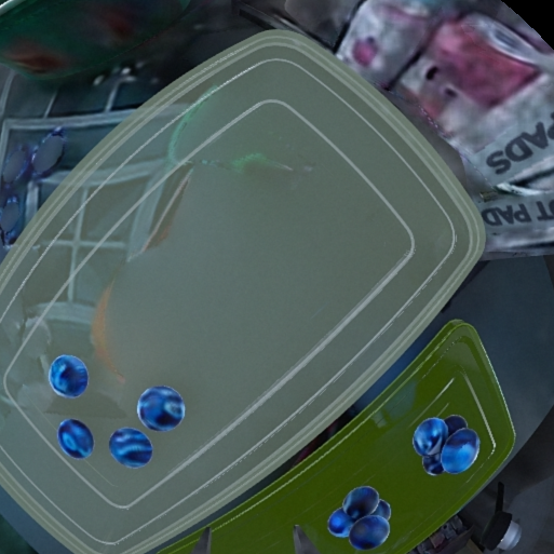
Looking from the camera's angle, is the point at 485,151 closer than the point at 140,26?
Yes

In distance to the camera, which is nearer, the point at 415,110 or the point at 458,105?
the point at 458,105

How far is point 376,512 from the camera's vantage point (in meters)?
0.138

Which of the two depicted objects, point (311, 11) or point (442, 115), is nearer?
point (442, 115)

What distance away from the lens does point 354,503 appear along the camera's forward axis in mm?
138

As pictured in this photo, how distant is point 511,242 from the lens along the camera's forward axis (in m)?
0.143

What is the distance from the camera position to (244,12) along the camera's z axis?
0.172m

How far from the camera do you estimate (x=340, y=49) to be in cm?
15.9

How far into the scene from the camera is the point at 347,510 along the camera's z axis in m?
0.139

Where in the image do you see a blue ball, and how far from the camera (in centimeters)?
(162,409), 13.2 centimeters

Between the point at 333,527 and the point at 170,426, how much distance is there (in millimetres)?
129

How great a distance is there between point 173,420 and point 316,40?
0.277 m

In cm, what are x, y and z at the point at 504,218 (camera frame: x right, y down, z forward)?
(14.2, -4.3, 14.1)

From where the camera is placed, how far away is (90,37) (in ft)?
0.408

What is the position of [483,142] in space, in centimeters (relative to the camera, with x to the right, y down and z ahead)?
(11.2, -7.7, 11.9)

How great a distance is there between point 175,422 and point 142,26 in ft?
0.913

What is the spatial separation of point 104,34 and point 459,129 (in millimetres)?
234

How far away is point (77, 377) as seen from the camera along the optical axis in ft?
0.425
